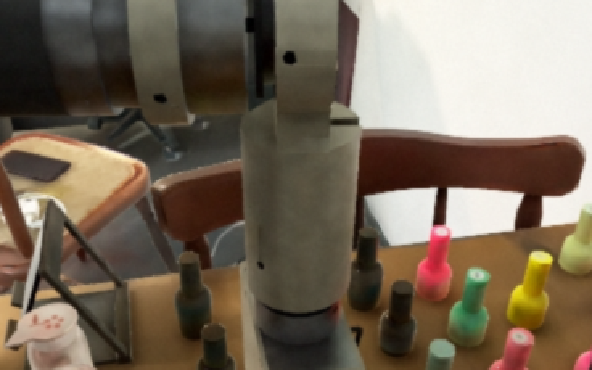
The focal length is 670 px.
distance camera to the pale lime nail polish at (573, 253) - 629 mm
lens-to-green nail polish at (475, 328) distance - 546 mm
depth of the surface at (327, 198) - 234 mm
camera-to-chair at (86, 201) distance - 1326 mm
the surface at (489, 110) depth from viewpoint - 1243 mm
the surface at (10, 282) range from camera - 1173 mm
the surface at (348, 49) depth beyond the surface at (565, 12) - 1069 mm
